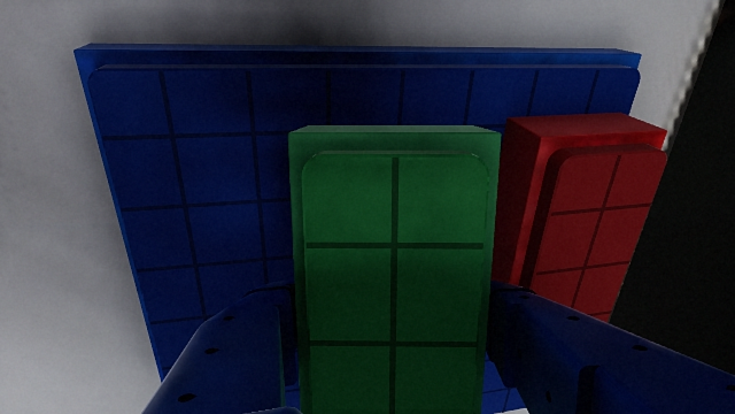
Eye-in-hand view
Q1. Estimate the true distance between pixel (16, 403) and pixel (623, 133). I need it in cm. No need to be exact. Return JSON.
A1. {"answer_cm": 18}

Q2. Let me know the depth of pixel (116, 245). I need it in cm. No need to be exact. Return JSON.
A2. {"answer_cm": 11}

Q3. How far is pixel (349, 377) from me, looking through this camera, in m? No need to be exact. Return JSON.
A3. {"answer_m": 0.07}

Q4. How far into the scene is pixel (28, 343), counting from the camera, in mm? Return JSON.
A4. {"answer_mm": 119}

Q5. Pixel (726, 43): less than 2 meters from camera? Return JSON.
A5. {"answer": true}

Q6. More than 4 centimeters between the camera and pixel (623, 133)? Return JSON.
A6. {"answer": true}

